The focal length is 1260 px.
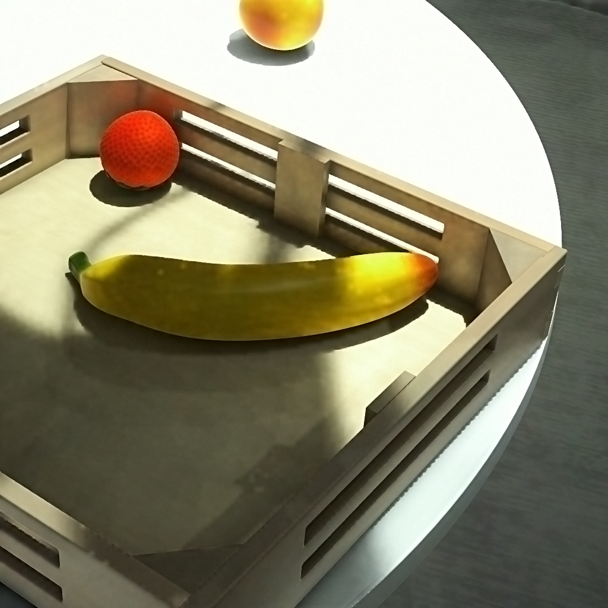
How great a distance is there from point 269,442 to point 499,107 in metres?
0.359

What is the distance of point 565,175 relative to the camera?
7.234ft

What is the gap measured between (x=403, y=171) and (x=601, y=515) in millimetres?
930

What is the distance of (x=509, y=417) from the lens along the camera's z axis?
586mm

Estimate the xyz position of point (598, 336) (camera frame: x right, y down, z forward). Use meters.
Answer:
(0.433, 0.048, 1.847)

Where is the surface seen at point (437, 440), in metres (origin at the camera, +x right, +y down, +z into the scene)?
(0.059, 0.060, 0.554)

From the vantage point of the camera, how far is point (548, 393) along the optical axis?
5.697 feet

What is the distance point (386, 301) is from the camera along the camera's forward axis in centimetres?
60.8

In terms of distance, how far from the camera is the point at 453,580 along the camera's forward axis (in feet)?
4.793

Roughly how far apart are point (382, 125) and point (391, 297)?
216mm

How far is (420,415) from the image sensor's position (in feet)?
1.744

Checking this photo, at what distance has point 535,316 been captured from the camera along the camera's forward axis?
0.602 m

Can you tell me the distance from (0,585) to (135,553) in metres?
0.053

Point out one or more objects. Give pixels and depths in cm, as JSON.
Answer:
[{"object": "yellow banana", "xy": [354, 290], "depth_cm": 59.8}, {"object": "red round fruit", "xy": [154, 148], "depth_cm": 68.2}]

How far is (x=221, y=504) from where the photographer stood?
0.523 metres

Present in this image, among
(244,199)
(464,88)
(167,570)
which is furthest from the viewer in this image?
(464,88)

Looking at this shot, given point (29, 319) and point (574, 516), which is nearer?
point (29, 319)

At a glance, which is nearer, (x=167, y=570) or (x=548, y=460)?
(x=167, y=570)
